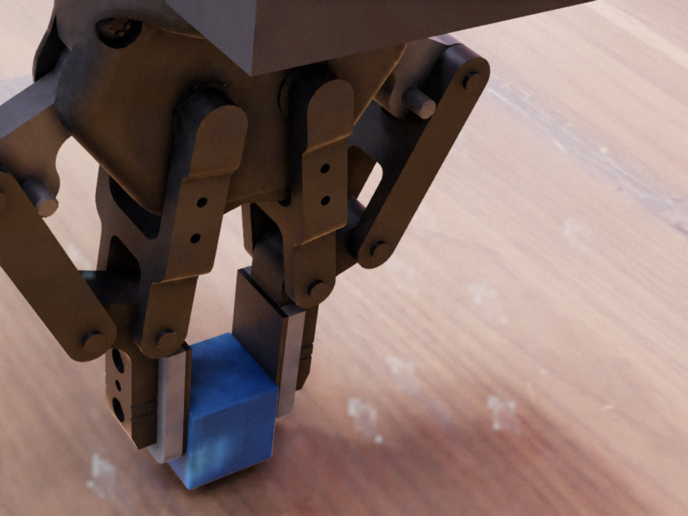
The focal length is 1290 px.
* **depth at the blue block at pixel (232, 396):** 32.2 cm.
* **which nearer the spot at pixel (629, 138) or the spot at pixel (321, 417):** The spot at pixel (321, 417).
* **line length the spot at pixel (321, 417) to the blue block at pixel (232, 396):** 4.6 cm.
